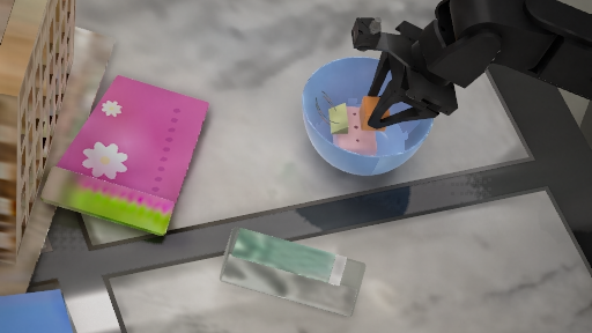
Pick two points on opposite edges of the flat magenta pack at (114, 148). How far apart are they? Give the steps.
Real size ~ 12.8 cm
Edges: (76, 135), (185, 172)
Size in pixels = sqrt((185 - 76)**2 + (172 - 135)**2) = 115 px
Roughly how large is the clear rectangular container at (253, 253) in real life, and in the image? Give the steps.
Real size ~ 14.7 cm
Edges: (224, 252), (359, 290)
Size in pixels = sqrt((359 - 224)**2 + (290 - 252)**2) = 140 px
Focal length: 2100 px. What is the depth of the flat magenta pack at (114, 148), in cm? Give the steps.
Distance = focal length * real size / size in pixels = 2100 * 12.8 / 115 = 233.7 cm
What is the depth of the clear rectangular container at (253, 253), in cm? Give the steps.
Distance = focal length * real size / size in pixels = 2100 * 14.7 / 140 = 220.5 cm
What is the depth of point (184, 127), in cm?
235.5
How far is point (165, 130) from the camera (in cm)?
234.8
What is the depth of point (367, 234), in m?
2.305
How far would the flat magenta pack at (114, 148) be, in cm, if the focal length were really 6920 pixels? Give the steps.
Distance = focal length * real size / size in pixels = 6920 * 12.8 / 115 = 770.2 cm
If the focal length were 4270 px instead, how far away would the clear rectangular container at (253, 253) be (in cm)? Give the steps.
Distance = focal length * real size / size in pixels = 4270 * 14.7 / 140 = 448.4 cm
